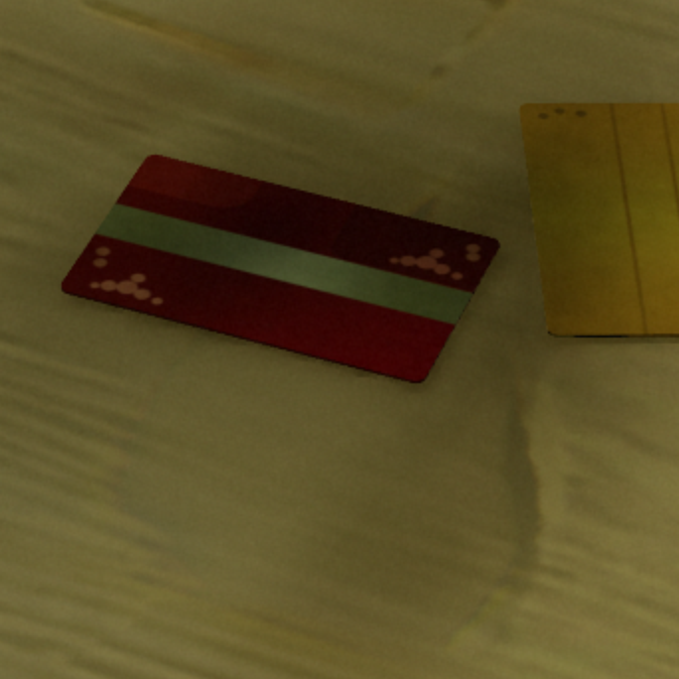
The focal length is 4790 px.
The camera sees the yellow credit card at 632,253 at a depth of 109cm.
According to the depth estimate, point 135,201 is 109cm from the camera.
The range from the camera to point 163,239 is 108cm.
